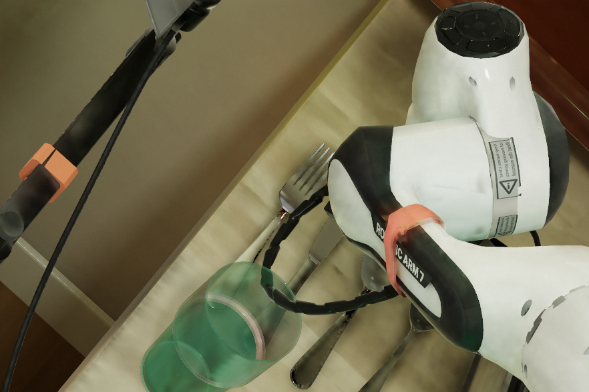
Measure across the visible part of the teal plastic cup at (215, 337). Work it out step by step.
True size: about 8.3 cm
Edges: (183, 301), (254, 379)
Size in the image = sqrt((254 - 183)^2 + (379 - 301)^2) = 105 px
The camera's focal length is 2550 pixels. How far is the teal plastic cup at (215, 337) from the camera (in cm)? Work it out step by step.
Depth = focal length * true size / size in the image = 2550 * 8.3 / 105 = 201.6 cm
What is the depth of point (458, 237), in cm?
194.9
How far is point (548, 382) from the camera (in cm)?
170.1
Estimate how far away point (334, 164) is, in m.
1.945
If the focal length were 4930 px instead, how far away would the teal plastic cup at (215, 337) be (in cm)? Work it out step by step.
Depth = focal length * true size / size in the image = 4930 * 8.3 / 105 = 389.7 cm
